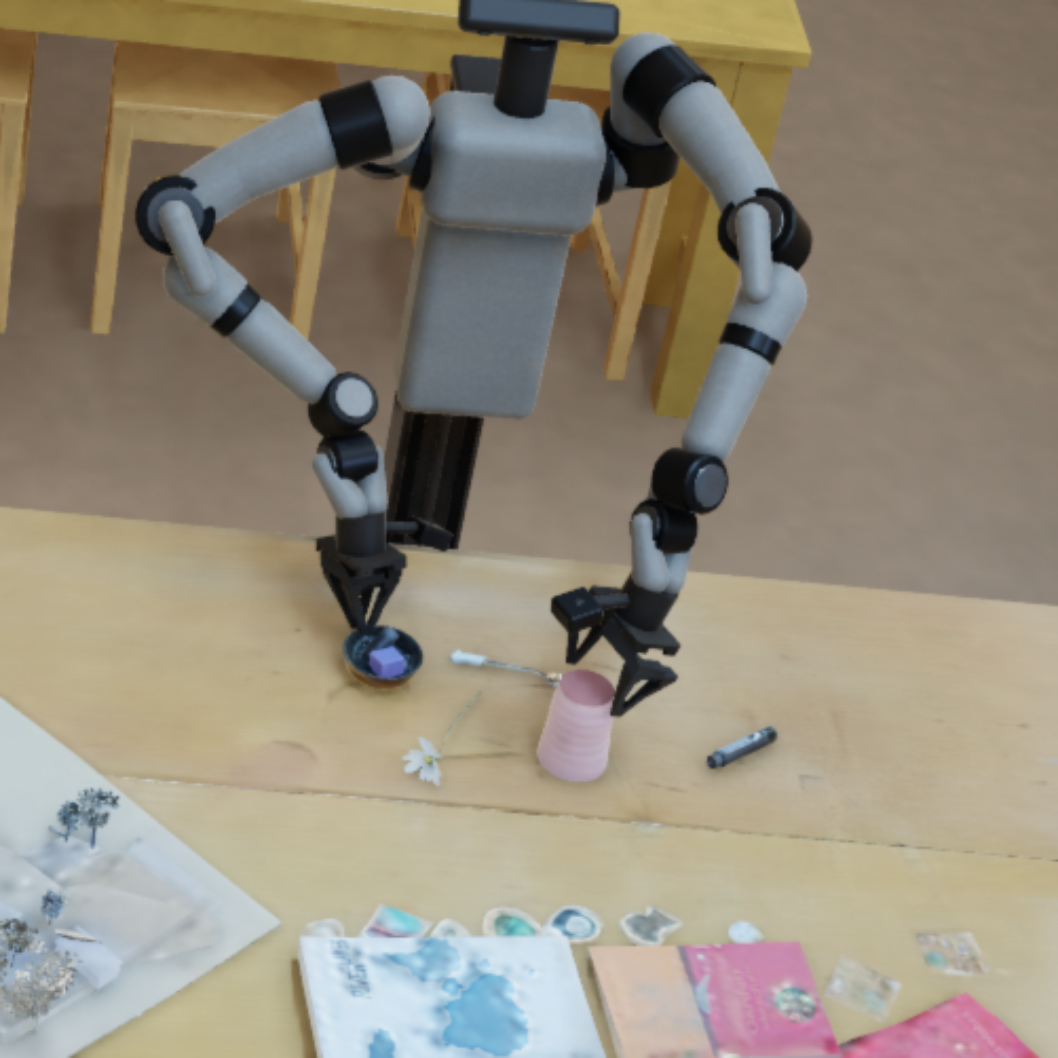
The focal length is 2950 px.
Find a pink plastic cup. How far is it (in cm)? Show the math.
Position in the image: (581, 723)
Edges: (566, 780), (593, 671)
Size in the image = √((593 - 566)² + (780 - 671)²) = 112 px
True size ≈ 12.3 cm
Distance = focal length × true size / size in the image = 2950 × 12.3 / 112 = 324.0 cm
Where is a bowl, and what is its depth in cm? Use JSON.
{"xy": [353, 645], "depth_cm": 334.0}
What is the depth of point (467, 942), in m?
2.965
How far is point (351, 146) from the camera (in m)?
3.219
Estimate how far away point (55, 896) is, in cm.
291.7
